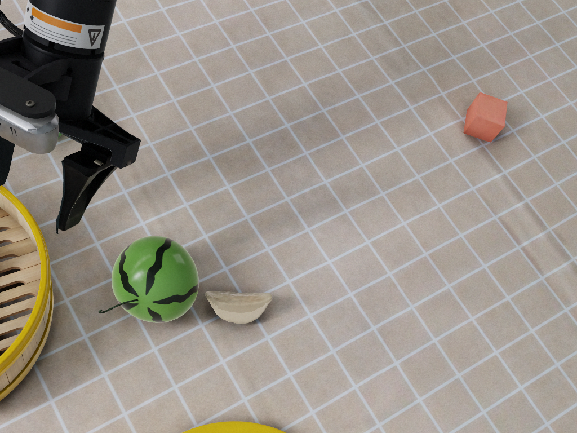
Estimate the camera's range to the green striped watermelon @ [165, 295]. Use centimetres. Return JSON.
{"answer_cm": 63.0}
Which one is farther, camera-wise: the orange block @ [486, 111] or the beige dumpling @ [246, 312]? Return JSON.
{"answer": "orange block"}
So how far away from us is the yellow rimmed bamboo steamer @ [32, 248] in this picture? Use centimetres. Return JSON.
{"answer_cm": 66.7}
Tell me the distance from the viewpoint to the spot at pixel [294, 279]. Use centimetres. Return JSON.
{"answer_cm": 72.9}
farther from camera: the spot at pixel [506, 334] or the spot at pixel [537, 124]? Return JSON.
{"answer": "spot at pixel [537, 124]"}
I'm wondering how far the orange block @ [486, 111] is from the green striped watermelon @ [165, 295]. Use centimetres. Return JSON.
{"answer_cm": 41.5}
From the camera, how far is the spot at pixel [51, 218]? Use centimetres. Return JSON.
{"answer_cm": 71.4}
